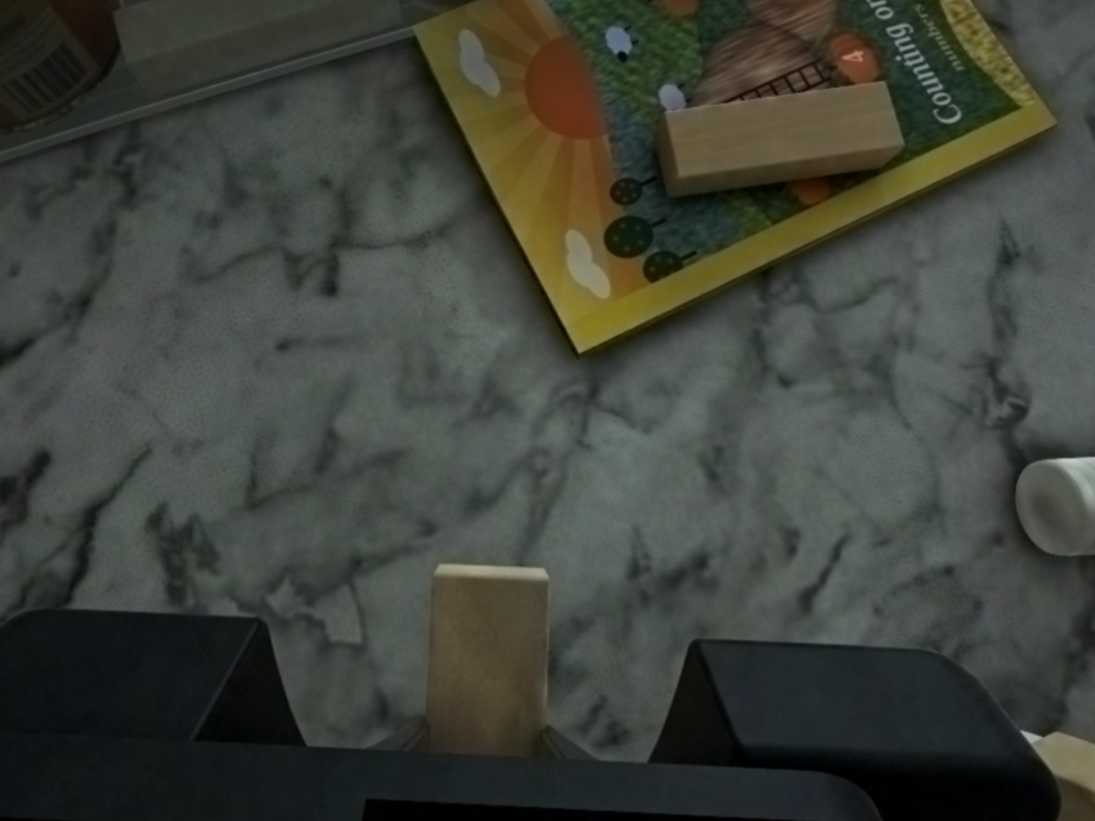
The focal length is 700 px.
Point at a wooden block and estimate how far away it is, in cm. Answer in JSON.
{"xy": [770, 156], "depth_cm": 22.6}
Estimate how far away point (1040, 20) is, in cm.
26.7
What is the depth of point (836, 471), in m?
0.229
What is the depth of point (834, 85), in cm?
24.9
